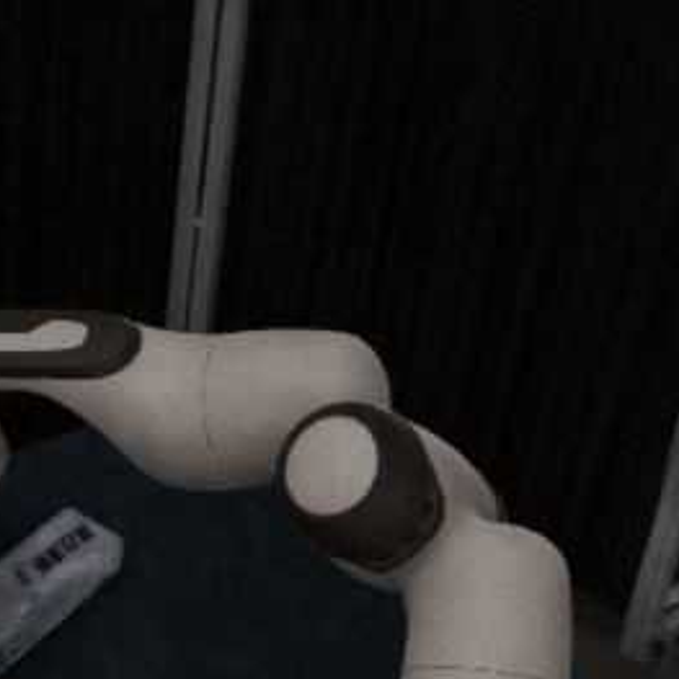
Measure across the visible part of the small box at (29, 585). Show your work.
Actual size ≈ 7.4 cm
Endpoints: (5, 557), (60, 621)
Size in pixels = √((60 − 5)² + (621 − 557)²) = 84 px
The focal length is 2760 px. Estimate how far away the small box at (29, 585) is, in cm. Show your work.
Distance from the camera = focal length × actual size ÷ size in pixels = 2760 × 7.4 ÷ 84 = 243.1 cm
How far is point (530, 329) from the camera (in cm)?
304.1
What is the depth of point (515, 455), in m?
3.187
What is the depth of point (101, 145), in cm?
288.6
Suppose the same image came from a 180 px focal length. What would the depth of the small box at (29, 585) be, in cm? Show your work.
Distance from the camera = focal length × actual size ÷ size in pixels = 180 × 7.4 ÷ 84 = 15.9 cm
